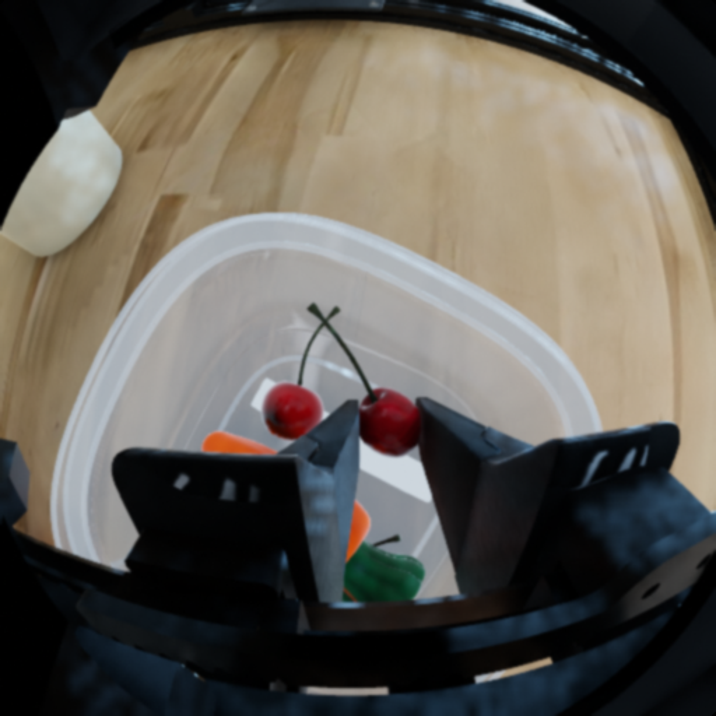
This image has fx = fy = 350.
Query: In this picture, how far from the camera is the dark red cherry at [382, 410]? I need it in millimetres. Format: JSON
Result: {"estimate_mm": 95}
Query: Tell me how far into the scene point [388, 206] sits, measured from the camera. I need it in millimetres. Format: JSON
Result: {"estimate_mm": 160}
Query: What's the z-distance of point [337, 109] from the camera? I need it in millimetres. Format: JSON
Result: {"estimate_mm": 175}
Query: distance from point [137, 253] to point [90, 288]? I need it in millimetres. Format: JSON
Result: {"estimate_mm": 37}
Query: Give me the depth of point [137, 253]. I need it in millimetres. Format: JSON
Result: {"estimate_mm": 158}
